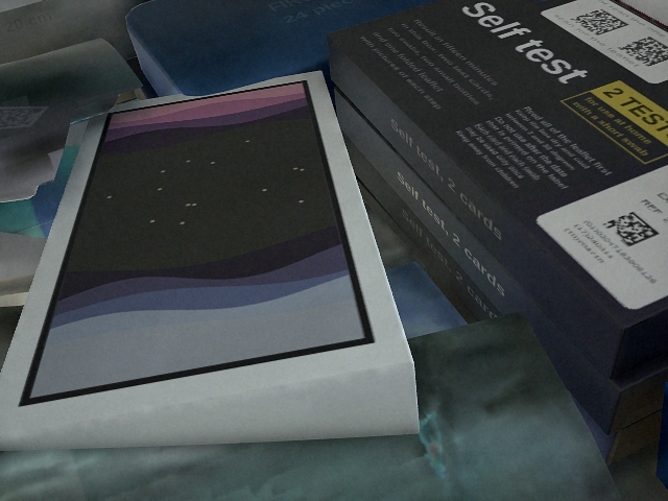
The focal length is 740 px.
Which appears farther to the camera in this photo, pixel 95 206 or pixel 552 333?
pixel 95 206

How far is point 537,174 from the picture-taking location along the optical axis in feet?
0.72

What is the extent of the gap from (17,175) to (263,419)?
0.13 metres

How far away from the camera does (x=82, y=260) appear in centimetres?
21.0

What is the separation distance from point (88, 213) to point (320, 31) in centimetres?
14.8

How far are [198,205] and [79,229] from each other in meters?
0.04

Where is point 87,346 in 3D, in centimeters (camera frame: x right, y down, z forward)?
(-6.0, 2.3, 17.9)

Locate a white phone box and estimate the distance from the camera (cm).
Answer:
(266,297), 18.5 cm

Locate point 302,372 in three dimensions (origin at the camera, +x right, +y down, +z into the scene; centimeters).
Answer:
(-0.7, 2.7, 16.2)

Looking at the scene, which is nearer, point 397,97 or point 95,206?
point 95,206

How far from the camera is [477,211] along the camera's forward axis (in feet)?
0.74

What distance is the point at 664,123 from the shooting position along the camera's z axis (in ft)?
0.76

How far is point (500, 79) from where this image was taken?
0.26 meters

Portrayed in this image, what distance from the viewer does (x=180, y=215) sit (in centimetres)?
22.4

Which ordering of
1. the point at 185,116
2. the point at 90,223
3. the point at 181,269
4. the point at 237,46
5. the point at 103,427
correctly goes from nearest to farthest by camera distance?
the point at 103,427 < the point at 181,269 < the point at 90,223 < the point at 185,116 < the point at 237,46

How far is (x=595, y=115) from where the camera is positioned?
23.8 cm

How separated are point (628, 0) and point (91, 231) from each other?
22.9cm

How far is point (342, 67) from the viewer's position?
290 mm
